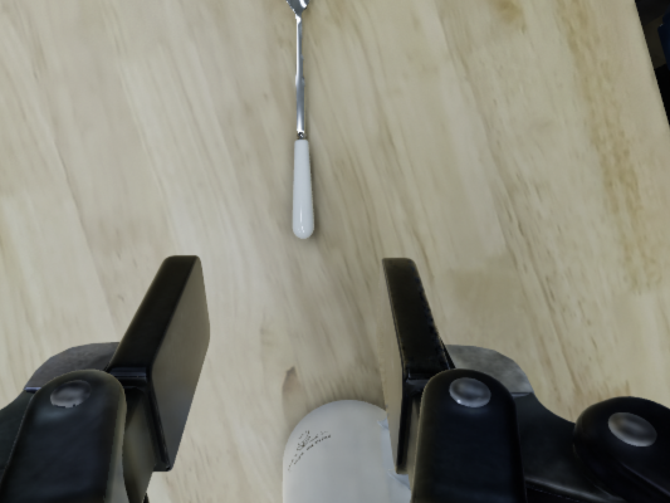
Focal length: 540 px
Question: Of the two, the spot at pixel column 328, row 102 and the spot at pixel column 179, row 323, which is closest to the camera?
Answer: the spot at pixel column 179, row 323

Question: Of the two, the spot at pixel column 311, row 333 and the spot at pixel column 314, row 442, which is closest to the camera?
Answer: the spot at pixel column 314, row 442

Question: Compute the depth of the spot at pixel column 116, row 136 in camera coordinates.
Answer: 13 inches

